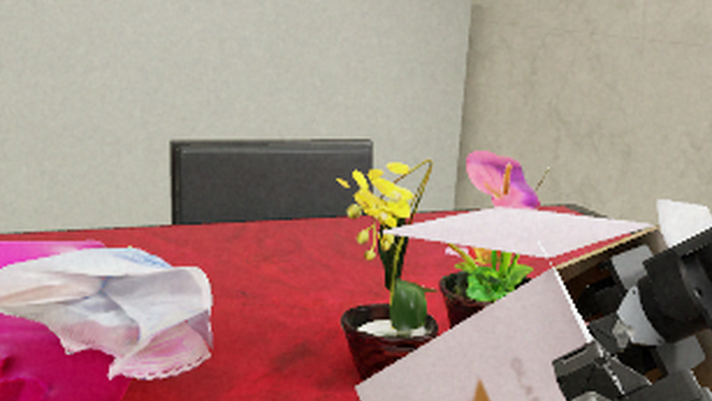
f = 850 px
Input: How far from the camera would you say the surface at (284,209) is? Tell me briefly.
Output: About 179.6 cm from the camera.
Input: Guess how far the surface at (694,242) is from the lens. Tell me briefly.
Output: I'd say 60.0 cm.
Input: How far does the camera sit from the dark woven flower pot at (409,325)? Tell me briefly.
Output: 100.0 cm or so.
Input: Does the surface at (710,137) appear closer to the camera than the surface at (701,325) in this picture? True or false?
Output: False.
